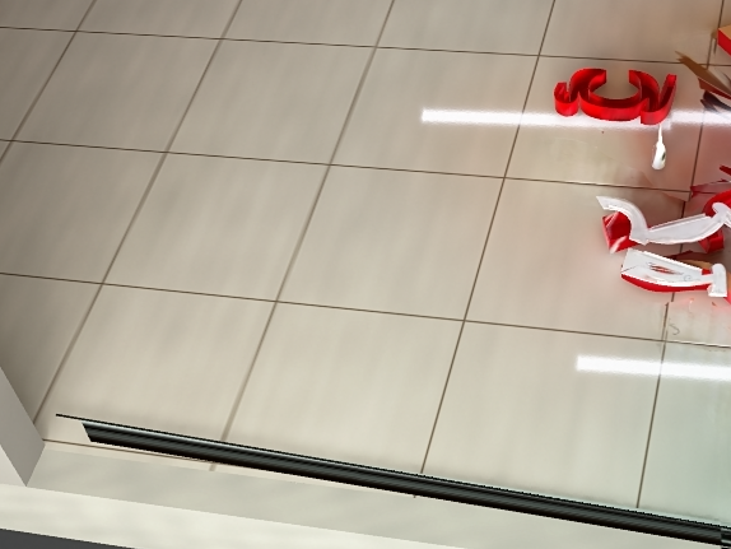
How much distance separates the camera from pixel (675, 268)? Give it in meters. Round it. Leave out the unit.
2.9
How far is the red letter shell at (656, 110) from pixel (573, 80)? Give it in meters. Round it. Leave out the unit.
0.2
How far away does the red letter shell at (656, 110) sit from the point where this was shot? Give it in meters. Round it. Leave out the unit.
3.3
